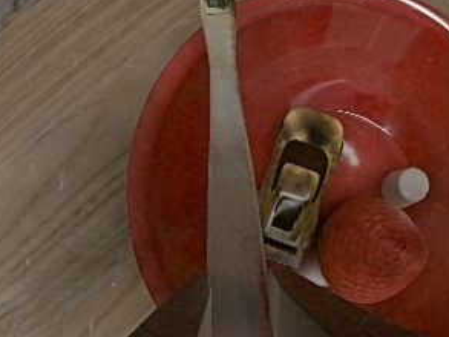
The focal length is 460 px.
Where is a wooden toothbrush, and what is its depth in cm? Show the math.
Pixel: (238, 225)
Edges: (206, 249), (263, 246)
Apparent span = sqrt((263 - 206)^2 + (249 - 246)^2) = 57 px
Physical span: about 1.4 cm
Distance = focal length * physical span / apparent span = 460 * 1.4 / 57 = 11.3 cm
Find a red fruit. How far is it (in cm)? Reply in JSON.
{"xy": [385, 250], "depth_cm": 14.6}
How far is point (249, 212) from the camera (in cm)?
11.0
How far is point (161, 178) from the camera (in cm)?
16.7
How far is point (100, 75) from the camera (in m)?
0.226
